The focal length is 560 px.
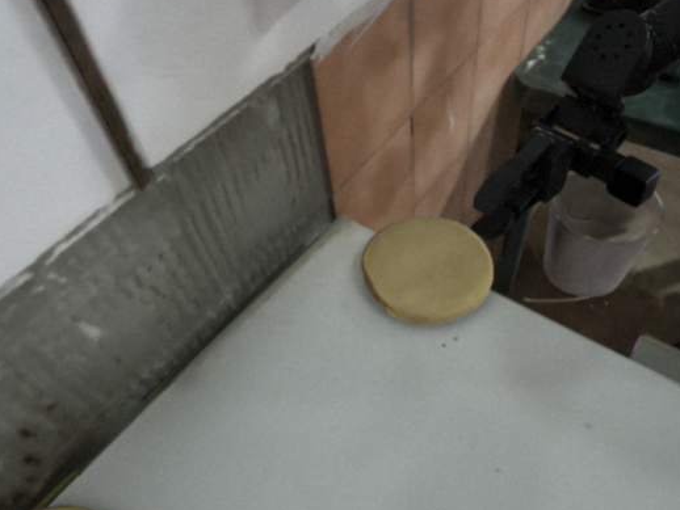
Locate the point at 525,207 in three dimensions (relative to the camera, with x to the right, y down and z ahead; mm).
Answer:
(247, -62, 733)

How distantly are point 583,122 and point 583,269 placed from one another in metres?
0.793

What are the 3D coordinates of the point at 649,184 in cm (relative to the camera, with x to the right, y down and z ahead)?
(37.0, -8.5, 65.9)

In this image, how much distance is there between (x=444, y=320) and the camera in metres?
0.589

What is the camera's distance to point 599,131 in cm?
73.8

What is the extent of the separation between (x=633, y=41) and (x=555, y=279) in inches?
38.69

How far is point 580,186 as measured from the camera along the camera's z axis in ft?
5.044

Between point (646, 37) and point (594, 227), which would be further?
point (594, 227)

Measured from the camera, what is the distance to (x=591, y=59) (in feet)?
2.284

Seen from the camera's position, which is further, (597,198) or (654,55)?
(597,198)

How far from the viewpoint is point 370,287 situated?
2.018ft

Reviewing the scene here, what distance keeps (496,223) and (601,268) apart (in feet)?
2.846

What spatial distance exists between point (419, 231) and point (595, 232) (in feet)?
3.877

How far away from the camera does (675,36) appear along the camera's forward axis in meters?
0.678

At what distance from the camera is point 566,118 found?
763 millimetres

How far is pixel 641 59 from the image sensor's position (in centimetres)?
67.5

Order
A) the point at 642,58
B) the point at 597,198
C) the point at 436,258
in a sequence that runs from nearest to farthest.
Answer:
the point at 436,258 < the point at 642,58 < the point at 597,198
